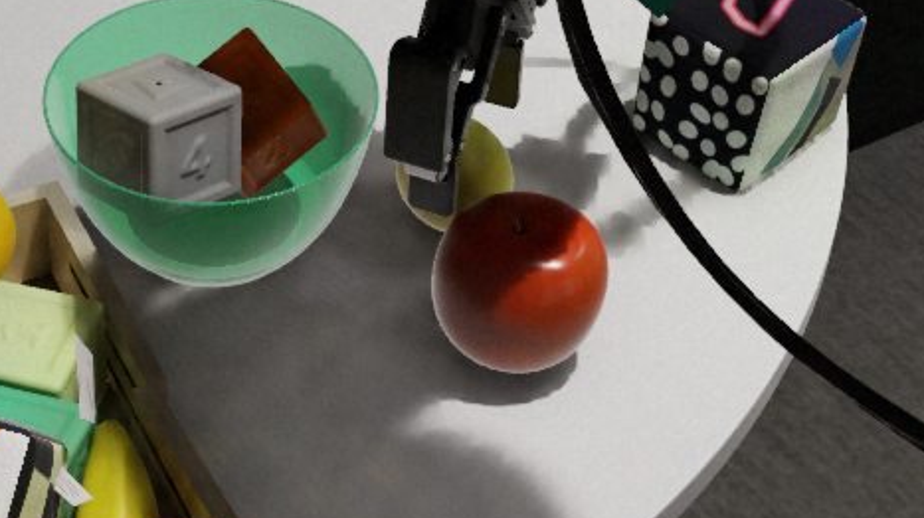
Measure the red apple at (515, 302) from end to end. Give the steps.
Actual span ≈ 7.9 cm
Edge pixels: (506, 371), (532, 192)
Apparent span = sqrt((532 - 506)^2 + (371 - 192)^2) = 181 px
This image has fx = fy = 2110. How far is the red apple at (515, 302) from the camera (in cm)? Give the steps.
Distance = focal length * actual span / apparent span = 2110 * 7.9 / 181 = 92.1 cm
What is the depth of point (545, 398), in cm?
92.8
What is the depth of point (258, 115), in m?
0.964
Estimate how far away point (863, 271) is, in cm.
206.6
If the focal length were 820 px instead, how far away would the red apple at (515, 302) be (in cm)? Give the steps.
Distance = focal length * actual span / apparent span = 820 * 7.9 / 181 = 35.8 cm
